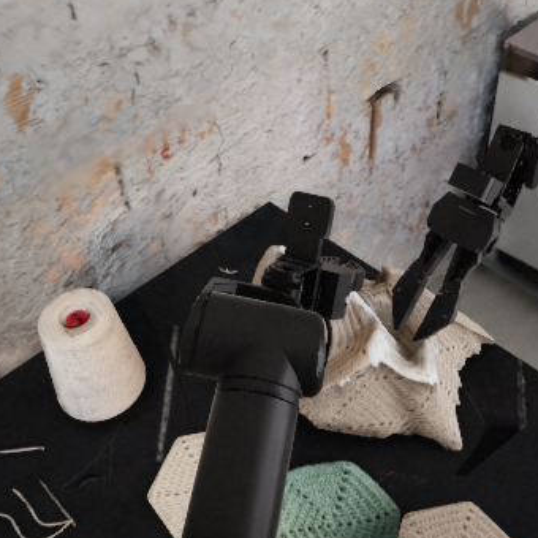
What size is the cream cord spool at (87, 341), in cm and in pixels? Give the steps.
Real size ≈ 18.7 cm
Edges: (71, 291), (113, 417)
Apparent size = √((113 − 71)² + (417 − 291)²) = 133 px
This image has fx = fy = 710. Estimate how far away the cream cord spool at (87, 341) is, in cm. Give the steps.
Distance from the camera = focal length × real size / apparent size = 710 × 18.7 / 133 = 99.8 cm
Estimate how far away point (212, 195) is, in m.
1.23
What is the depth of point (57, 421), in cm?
100.1
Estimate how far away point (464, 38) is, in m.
1.64
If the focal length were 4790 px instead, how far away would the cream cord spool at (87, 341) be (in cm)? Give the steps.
Distance from the camera = focal length × real size / apparent size = 4790 × 18.7 / 133 = 673.5 cm
